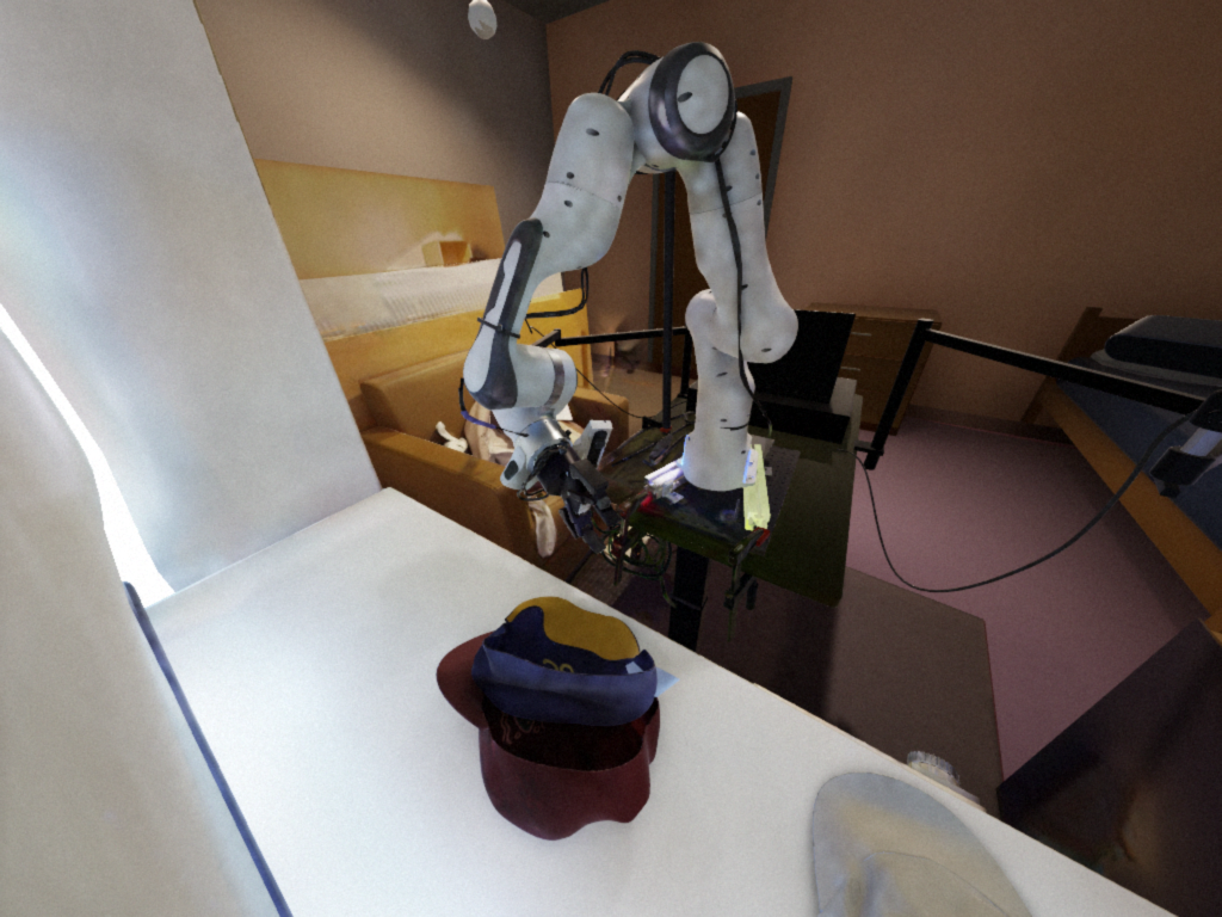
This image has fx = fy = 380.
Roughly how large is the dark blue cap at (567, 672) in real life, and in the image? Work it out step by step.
Physical size ≈ 17.6 cm
Endpoints: (510, 613), (618, 724)
Size in pixels = √((618 - 510)² + (724 - 613)²) = 155 px
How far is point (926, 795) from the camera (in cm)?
37.6
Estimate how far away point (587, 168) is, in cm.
47.2
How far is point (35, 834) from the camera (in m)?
0.112
